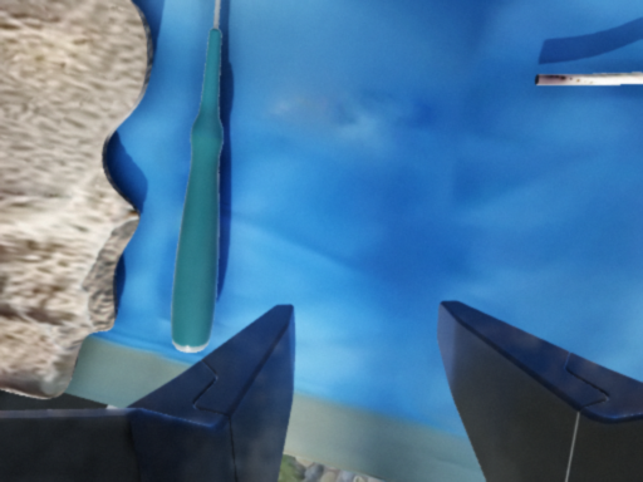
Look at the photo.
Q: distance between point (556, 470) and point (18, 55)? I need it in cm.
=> 17.2 cm
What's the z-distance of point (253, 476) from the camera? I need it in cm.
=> 6.9 cm
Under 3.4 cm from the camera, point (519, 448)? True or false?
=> false
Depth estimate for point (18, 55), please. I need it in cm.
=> 14.3 cm
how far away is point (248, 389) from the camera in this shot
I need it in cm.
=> 6.6 cm
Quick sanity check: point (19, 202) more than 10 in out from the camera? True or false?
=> false
